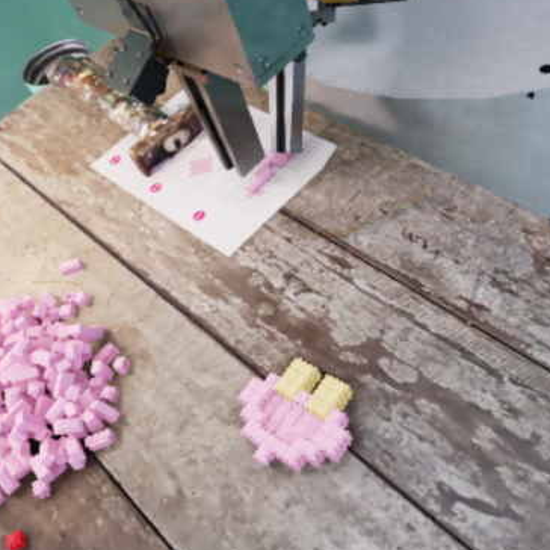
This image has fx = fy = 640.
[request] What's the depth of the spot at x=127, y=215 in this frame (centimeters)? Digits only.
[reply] 48.7
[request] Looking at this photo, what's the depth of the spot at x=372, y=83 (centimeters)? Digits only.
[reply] 51.0
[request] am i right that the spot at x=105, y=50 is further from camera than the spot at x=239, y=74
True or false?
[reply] True.
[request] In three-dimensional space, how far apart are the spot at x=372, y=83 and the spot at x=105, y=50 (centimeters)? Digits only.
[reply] 28.8
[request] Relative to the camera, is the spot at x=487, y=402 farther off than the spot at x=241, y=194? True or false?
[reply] False.
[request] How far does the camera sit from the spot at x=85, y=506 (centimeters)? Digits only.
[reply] 35.1
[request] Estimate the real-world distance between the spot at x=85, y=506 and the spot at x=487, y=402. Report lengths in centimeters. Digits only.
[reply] 22.2
